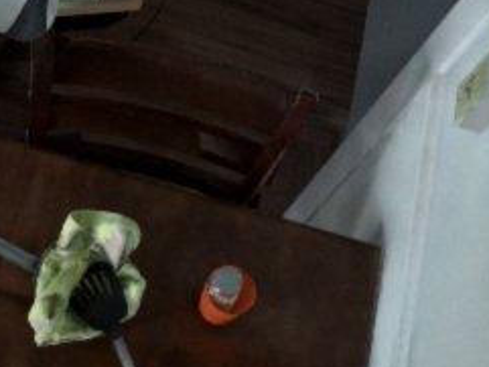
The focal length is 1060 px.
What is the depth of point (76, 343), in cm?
156.7
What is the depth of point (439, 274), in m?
1.51
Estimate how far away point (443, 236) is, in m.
1.53
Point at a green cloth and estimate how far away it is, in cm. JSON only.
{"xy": [55, 272], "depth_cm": 150.9}
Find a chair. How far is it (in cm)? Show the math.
Location: (220, 98)
Edges: (30, 77), (286, 150)
Apparent size = √((286 - 30)² + (150 - 77)²) = 266 px
Actual size ≈ 40.7 cm
Distance from the camera = focal length × actual size / apparent size = 1060 × 40.7 / 266 = 162.2 cm
